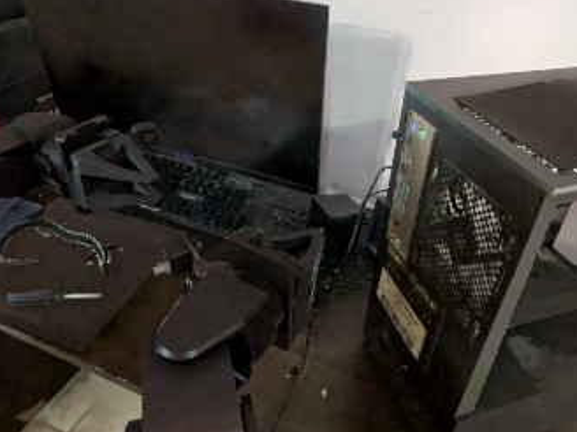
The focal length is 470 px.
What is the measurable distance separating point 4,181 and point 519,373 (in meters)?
0.594

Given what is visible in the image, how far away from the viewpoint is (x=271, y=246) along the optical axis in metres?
0.421

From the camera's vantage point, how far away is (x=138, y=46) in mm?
778

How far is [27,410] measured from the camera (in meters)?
1.352

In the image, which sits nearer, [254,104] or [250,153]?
[254,104]

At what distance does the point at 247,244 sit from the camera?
0.379 meters

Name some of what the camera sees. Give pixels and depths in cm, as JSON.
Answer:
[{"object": "black pc tower", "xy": [574, 304], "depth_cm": 52.2}, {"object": "black monitor", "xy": [236, 99], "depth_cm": 76.9}]

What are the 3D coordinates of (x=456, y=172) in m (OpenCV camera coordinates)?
(0.144, -0.037, 0.399)

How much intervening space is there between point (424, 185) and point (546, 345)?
26.3 centimetres

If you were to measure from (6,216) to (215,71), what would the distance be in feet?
1.529

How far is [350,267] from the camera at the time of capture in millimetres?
810

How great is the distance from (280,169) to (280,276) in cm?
47.0

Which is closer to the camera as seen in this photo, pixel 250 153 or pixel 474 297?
pixel 474 297

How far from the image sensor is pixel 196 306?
34.5cm

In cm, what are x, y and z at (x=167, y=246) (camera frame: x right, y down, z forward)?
(-10.8, 2.7, 43.3)

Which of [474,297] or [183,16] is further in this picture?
[183,16]

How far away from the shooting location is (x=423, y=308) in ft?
1.629

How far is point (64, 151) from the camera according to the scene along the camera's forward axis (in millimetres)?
511
